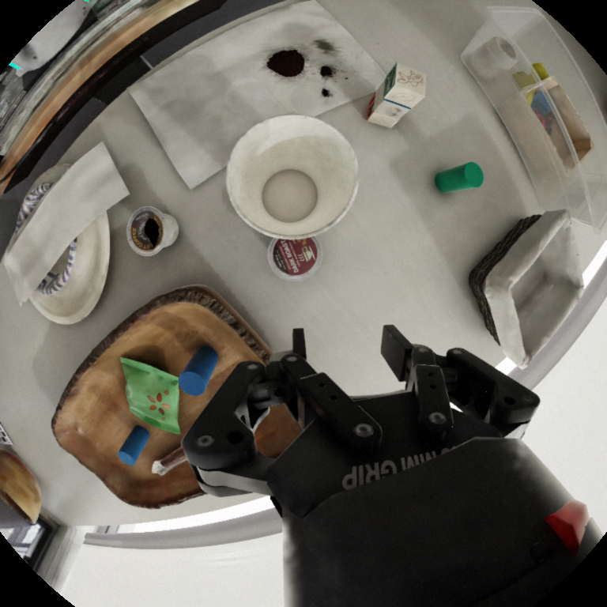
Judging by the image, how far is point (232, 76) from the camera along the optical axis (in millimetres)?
216

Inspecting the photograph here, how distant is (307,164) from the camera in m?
0.227

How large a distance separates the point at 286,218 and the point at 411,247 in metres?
0.150

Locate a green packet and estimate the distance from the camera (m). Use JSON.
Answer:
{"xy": [141, 386], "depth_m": 0.272}

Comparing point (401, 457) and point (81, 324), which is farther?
point (81, 324)

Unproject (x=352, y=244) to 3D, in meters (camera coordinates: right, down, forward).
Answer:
(0.055, -0.066, 0.284)

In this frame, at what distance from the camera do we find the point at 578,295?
9.20 inches

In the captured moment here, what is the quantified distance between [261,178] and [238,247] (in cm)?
8.1

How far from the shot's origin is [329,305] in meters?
0.301

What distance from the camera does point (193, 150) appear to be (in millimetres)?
235

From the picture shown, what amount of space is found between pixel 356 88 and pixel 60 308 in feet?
1.611

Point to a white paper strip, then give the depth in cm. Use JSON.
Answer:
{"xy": [37, 248], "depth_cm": 20.6}

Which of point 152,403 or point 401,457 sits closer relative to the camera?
point 401,457

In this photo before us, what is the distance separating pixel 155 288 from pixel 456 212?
1.263 ft

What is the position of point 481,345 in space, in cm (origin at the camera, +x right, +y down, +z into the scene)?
(27.6, 6.5, 33.7)

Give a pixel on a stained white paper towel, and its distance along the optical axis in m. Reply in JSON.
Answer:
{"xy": [218, 85], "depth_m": 0.218}

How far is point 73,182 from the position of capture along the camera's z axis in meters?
0.192

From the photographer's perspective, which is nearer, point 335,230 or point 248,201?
point 248,201

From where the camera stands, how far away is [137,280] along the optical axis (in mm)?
275

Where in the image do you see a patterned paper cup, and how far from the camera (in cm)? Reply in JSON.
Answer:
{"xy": [288, 182], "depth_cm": 25.4}

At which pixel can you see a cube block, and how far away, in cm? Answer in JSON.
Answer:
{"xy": [398, 84], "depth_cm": 15.8}

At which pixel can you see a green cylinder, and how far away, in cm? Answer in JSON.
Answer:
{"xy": [448, 182], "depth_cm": 24.2}

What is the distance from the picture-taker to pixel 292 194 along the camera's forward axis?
257 mm
